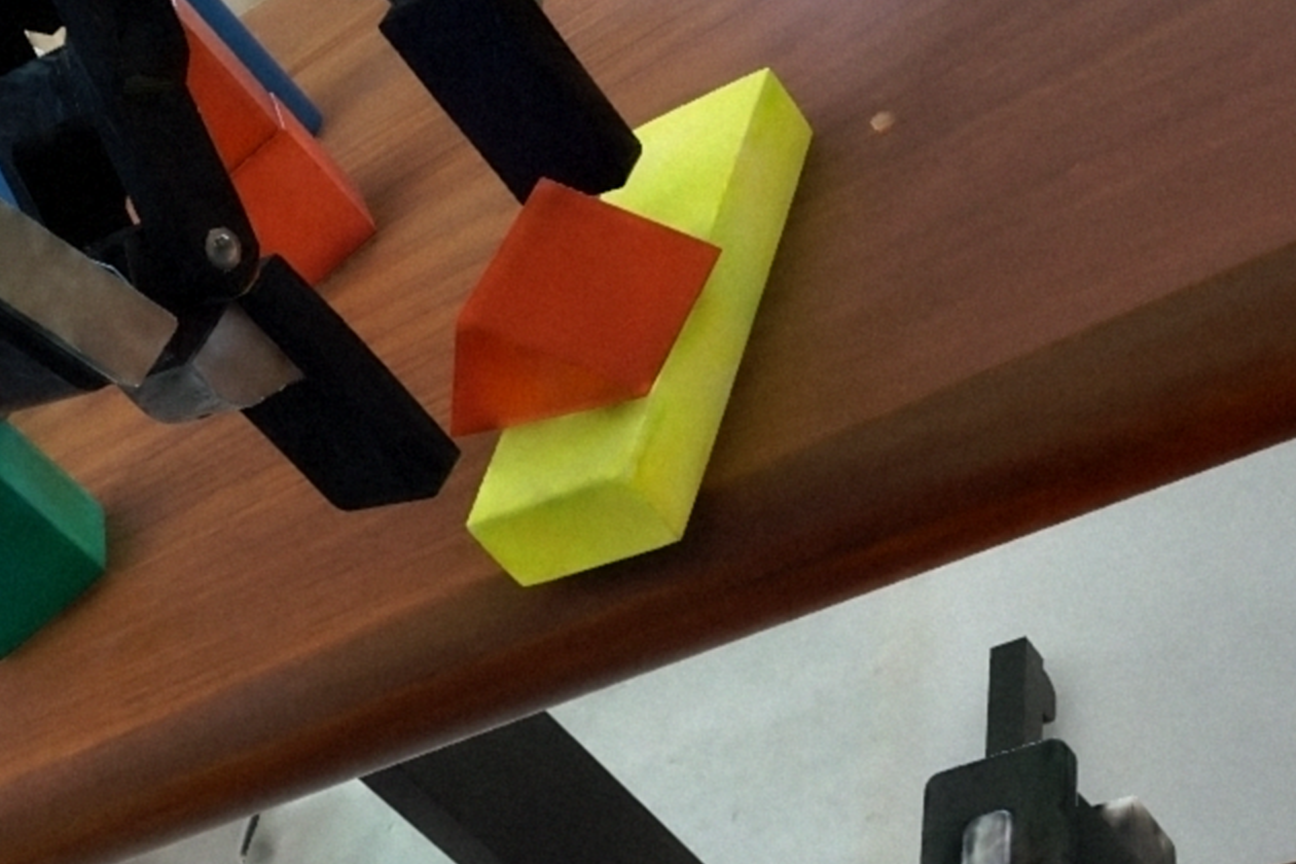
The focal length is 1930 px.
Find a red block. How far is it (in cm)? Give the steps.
Pixel: (548, 332)
Endpoints: (519, 425), (626, 210)
Span in the image = √((626 - 519)² + (425 - 210)²) = 240 px
Real span ≈ 3.4 cm
Distance from the camera = focal length · real span / span in the image = 1930 · 3.4 / 240 = 27.3 cm
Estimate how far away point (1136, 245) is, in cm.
23.9
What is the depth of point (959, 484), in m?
0.246
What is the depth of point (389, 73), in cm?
47.4
